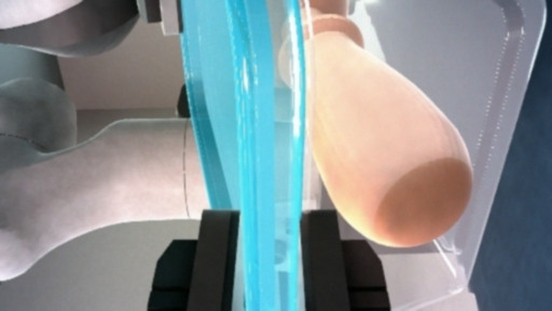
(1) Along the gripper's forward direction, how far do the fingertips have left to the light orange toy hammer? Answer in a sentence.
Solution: The light orange toy hammer lies ahead of the gripper tips, along the gripper axis, by 0.015 metres.
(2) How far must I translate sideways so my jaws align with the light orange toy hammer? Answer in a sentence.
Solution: The arm's lateral step to align the jaws with the light orange toy hammer is 0.029 metres to the right.
